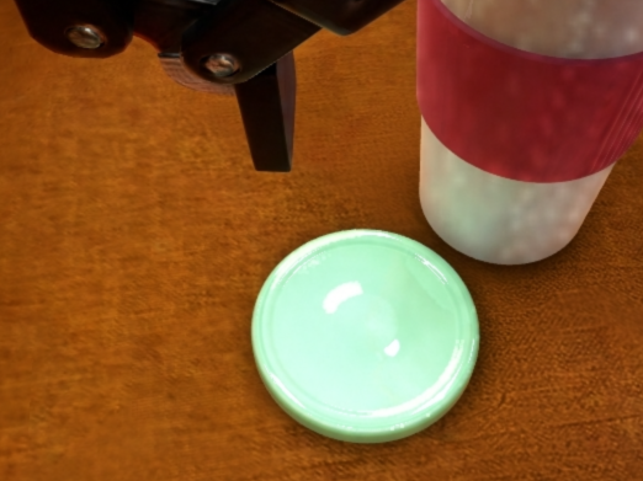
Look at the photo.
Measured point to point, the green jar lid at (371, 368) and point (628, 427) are 3.7 inches apart.
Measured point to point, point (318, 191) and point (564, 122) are 5.2 inches apart.
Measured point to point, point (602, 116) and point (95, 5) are 6.8 inches apart.
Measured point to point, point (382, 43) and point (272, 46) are 11.5 inches apart.
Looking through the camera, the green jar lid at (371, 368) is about 11.3 inches away.
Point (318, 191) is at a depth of 13.5 inches.
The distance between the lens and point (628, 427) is 11.2 inches.
